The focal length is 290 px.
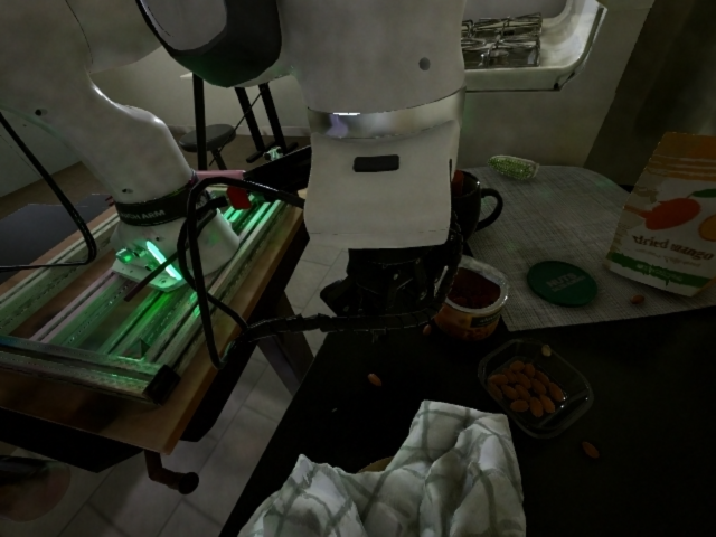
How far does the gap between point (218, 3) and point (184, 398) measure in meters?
0.420

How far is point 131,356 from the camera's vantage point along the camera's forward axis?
0.394m

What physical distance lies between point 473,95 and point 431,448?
2.370 feet

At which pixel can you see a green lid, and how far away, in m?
(548,283), 0.414 m

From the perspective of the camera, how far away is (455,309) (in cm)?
33.9

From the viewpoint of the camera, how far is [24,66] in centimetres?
26.6

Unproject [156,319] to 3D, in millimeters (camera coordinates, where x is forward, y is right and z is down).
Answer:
(446, -310, 78)

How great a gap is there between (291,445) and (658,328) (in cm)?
46.0

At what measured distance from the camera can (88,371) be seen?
1.246 feet

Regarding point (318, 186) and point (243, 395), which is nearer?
point (318, 186)

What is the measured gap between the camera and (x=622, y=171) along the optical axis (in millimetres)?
833

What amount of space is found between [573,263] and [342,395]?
0.395m

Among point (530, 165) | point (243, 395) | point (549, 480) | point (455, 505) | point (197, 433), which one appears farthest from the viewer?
point (243, 395)

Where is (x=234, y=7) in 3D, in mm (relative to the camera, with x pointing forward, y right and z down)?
(119, -51, -107)

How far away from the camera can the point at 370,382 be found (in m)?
0.353

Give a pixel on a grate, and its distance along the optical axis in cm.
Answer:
(519,19), 93.3 cm

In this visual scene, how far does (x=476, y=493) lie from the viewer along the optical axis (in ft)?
0.649

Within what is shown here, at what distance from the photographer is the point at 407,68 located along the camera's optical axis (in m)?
0.121

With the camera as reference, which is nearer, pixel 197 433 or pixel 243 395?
pixel 197 433
